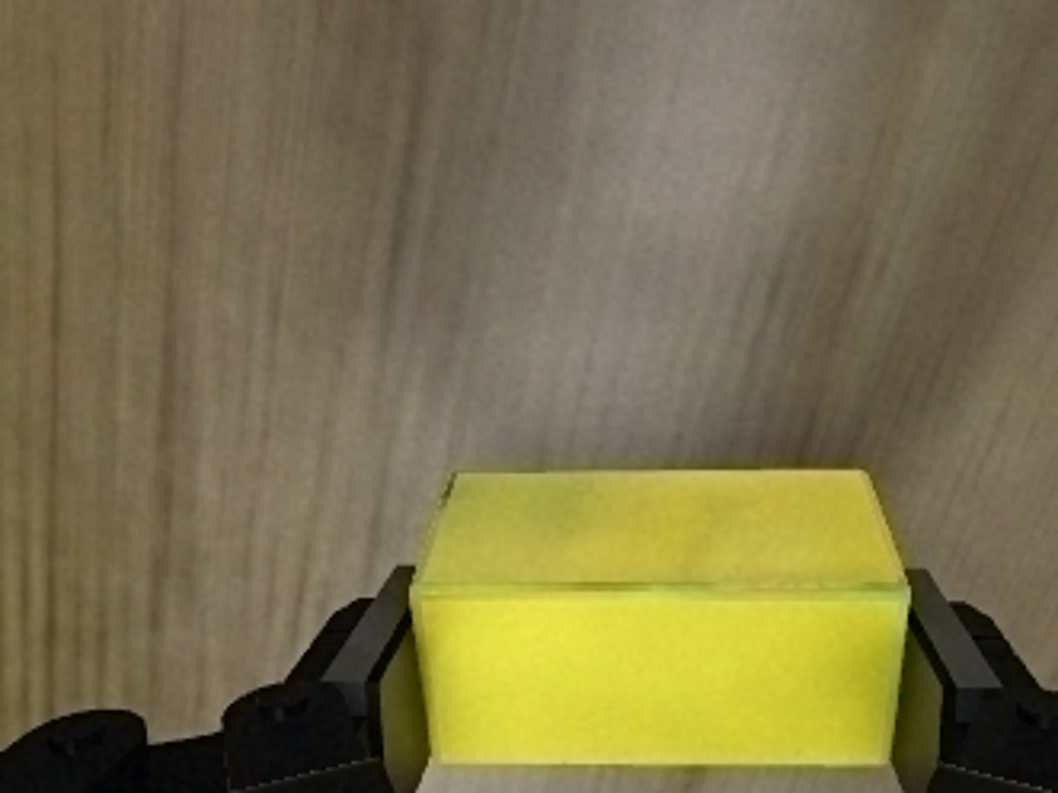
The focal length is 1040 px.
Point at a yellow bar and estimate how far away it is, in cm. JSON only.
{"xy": [628, 657], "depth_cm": 13.0}
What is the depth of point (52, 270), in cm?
16.4
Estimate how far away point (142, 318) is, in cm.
16.7
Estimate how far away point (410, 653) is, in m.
0.128
